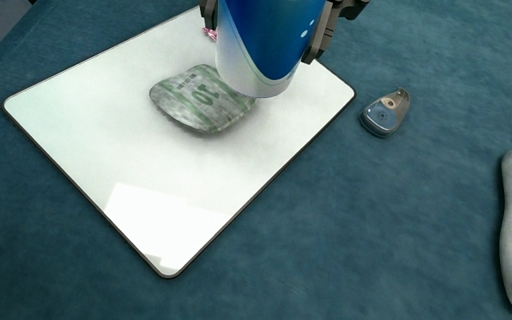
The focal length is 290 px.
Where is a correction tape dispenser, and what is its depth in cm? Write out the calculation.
Pixel: (390, 114)
Endpoints: (376, 99), (400, 123)
Size in pixels = √((400 - 376)² + (123 - 99)²) = 34 px
Physical size ≈ 3.9 cm
Distance from the camera = focal length × physical size / size in pixels = 290 × 3.9 / 34 = 33.3 cm
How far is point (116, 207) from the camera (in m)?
0.25
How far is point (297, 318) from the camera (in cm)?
24.1
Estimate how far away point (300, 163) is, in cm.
30.7
